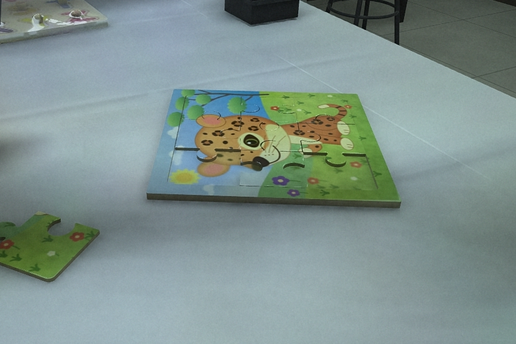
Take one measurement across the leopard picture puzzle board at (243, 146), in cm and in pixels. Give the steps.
True span ≈ 14.4 cm
Endpoints: (159, 143), (381, 151)
Span in the image = √((381 − 159)² + (151 − 143)²) = 222 px
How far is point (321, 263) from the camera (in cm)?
26.7
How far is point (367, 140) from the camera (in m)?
0.361
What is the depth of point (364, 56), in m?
0.505
